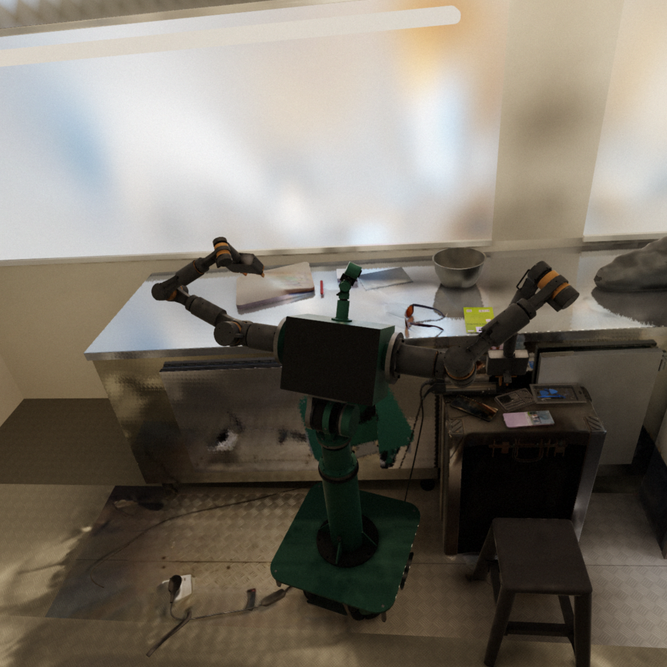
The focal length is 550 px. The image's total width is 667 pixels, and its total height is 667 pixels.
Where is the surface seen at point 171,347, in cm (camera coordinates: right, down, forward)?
(-65.0, 5.6, 219.0)

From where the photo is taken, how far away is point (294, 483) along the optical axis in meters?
2.77

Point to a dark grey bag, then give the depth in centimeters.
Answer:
(641, 274), 212.1 centimeters

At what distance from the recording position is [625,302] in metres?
2.14

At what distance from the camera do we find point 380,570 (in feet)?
6.78

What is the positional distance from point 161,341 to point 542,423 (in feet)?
4.96

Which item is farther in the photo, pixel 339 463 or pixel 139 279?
pixel 139 279

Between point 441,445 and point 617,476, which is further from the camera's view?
point 617,476

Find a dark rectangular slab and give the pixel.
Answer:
(483, 409)

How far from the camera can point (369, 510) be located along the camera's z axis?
2.30 m

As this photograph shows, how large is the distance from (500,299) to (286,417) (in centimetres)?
101.9

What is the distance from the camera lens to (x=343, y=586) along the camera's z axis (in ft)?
6.65

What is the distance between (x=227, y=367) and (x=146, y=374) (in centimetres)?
36.6

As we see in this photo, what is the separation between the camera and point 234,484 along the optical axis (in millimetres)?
2799

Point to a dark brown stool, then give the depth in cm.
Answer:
(551,571), 180.3 cm

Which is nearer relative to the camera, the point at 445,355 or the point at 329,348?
the point at 445,355

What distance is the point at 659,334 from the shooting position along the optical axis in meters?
2.00

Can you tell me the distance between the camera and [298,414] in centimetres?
230.8

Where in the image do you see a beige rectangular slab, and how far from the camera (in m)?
[299, 280], 2.530 m

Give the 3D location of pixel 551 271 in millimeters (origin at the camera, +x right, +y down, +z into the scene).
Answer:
(630, -179, 1578)

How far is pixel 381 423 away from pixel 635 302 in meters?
1.11
